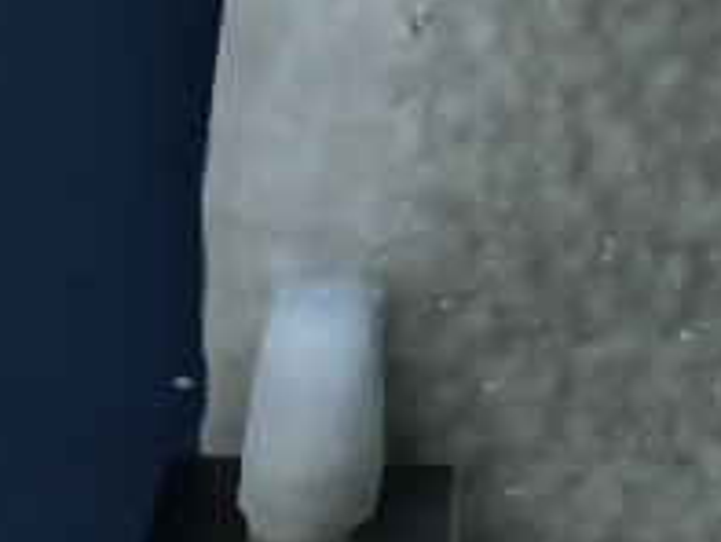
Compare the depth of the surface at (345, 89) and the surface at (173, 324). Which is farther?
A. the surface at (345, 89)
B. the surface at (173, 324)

B

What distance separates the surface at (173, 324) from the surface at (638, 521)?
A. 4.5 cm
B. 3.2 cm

A

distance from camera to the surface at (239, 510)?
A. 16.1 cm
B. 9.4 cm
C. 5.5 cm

A

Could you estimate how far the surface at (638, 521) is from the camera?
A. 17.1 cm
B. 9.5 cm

A

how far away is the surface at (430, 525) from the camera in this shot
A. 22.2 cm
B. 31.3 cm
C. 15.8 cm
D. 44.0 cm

C

